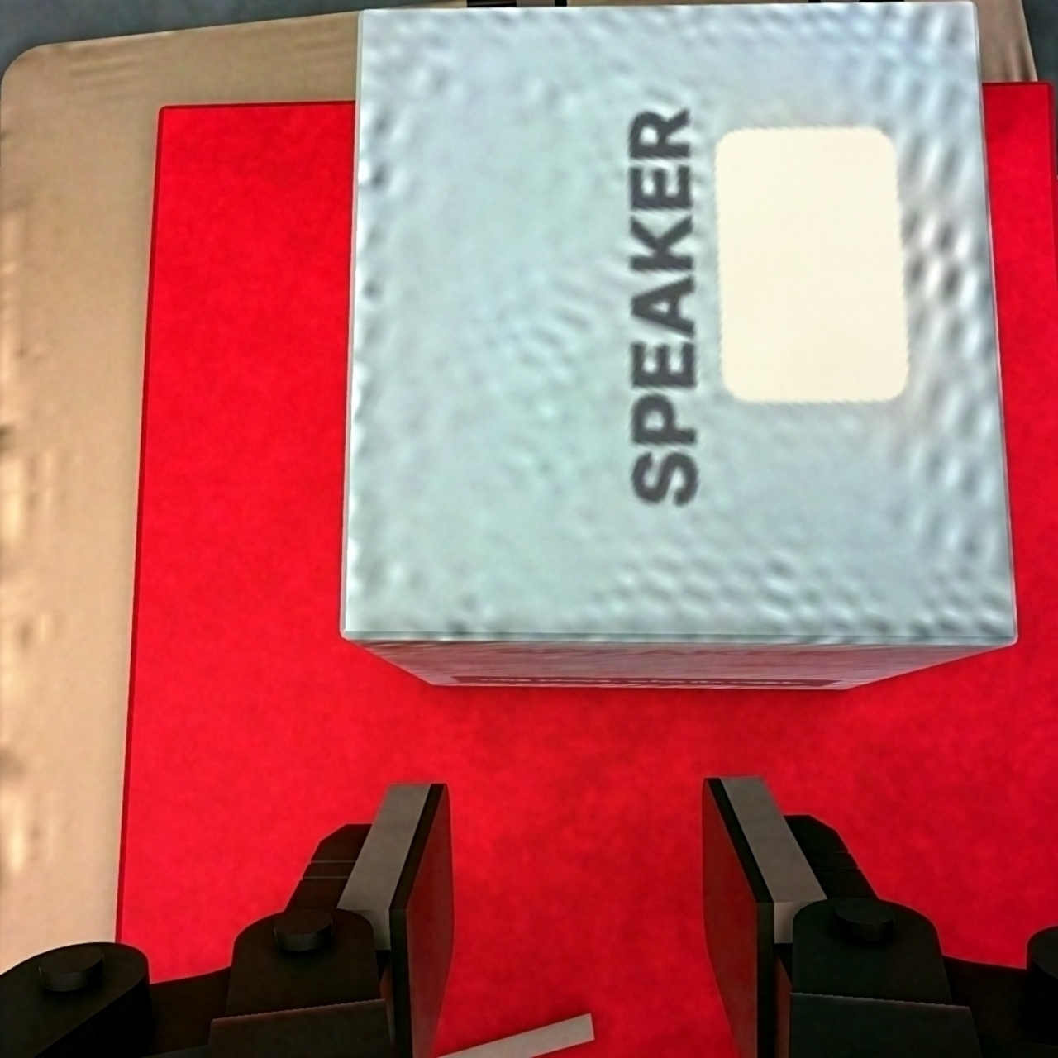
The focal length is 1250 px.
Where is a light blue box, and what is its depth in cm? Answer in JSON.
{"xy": [660, 334], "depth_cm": 13.1}
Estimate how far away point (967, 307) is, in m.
0.131
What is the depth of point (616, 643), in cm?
12.7
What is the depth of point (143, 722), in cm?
21.0
